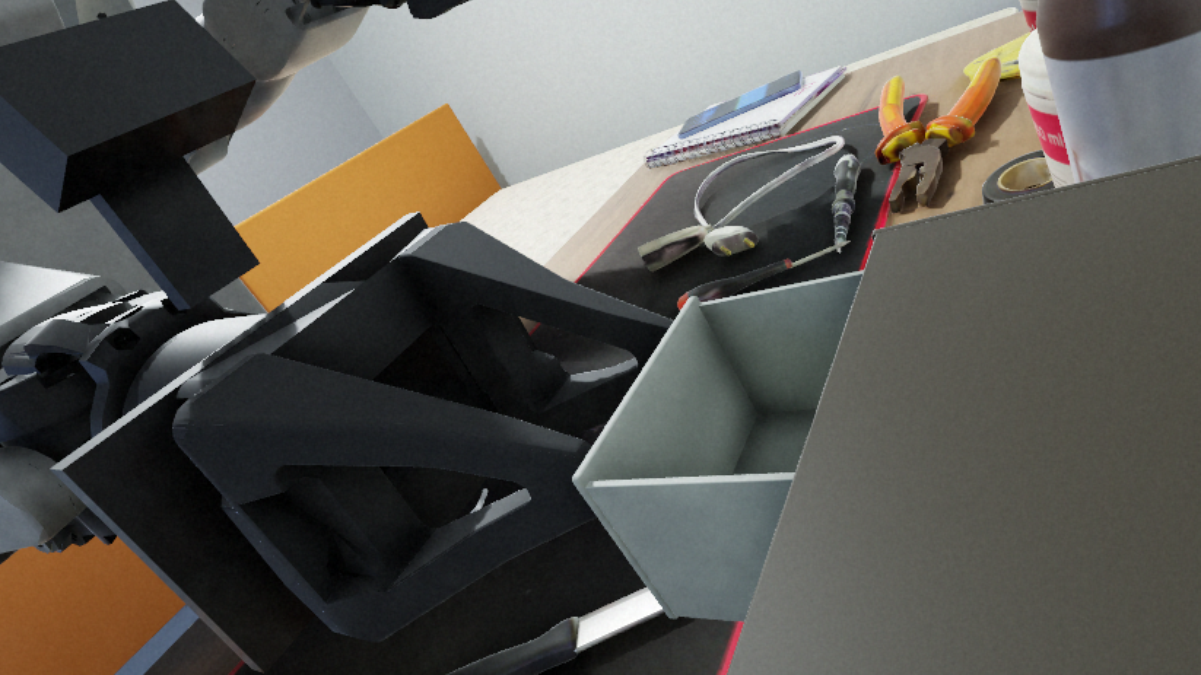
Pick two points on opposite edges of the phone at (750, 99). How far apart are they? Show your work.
Actual size ≈ 16.7 cm
Edge pixels: (680, 130), (802, 78)
Size in the image = √((802 − 680)² + (130 − 78)²) = 133 px
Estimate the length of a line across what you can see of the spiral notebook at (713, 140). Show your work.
Actual size ≈ 23.6 cm
Edge pixels: (649, 168), (830, 91)
Size in the image = √((830 − 649)² + (168 − 91)²) = 197 px
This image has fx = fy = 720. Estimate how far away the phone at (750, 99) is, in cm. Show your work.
Distance from the camera = focal length × actual size / size in the image = 720 × 16.7 / 133 = 90.4 cm
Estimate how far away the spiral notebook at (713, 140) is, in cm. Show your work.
Distance from the camera = focal length × actual size / size in the image = 720 × 23.6 / 197 = 86.3 cm
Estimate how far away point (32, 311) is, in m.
0.261
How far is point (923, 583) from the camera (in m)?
0.068
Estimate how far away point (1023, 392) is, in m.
0.082
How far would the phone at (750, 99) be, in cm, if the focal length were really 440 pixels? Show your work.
Distance from the camera = focal length × actual size / size in the image = 440 × 16.7 / 133 = 55.2 cm
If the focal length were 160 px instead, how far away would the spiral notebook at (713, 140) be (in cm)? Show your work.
Distance from the camera = focal length × actual size / size in the image = 160 × 23.6 / 197 = 19.2 cm
